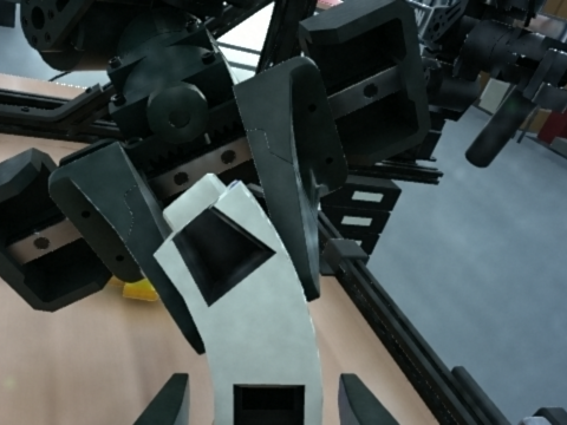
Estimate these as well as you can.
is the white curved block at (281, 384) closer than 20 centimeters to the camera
yes

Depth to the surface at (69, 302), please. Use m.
About 0.208 meters.

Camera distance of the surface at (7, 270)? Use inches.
About 7.5 inches from the camera.

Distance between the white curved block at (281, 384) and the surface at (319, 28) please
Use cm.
About 11.9 centimeters apart.

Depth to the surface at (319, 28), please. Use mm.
About 178 millimeters.

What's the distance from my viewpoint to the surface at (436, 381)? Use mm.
The camera is 341 millimeters from the surface at (436, 381).

